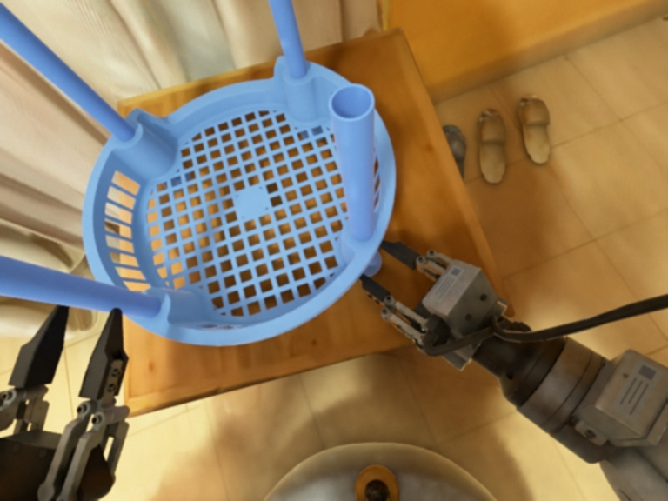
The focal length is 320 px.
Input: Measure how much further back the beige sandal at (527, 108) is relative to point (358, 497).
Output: 43.8 centimeters.
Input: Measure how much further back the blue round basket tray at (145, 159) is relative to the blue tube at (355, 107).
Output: 22.5 centimeters.
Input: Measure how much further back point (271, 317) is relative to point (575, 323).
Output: 14.7 centimeters.
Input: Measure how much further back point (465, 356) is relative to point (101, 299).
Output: 3.7 centimeters.
